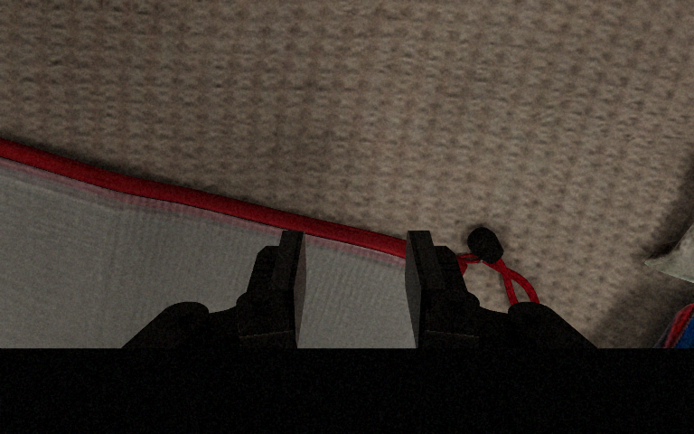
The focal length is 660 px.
Input: How far away from the viewer does pixel <51, 220> sit? Tell me briefly.
Output: Pixel <51, 220> sits about 295 millimetres away.
Input: What's the distance between pixel <51, 220> and pixel <192, 209>? Tell me briefly.
Output: 64 millimetres or so.
Input: Who's farther from the camera here, pixel <415, 262> or pixel <260, 426>? Tell me briefly.
Output: Pixel <415, 262>, it's more distant.
Input: I'm wondering how far pixel <36, 301> is from pixel <260, 426>. Tell me briefly.
Output: About 309 millimetres.
Input: Tell me the distance between the camera and pixel <192, 209>. Tell me briefly.
Output: Approximately 296 millimetres.
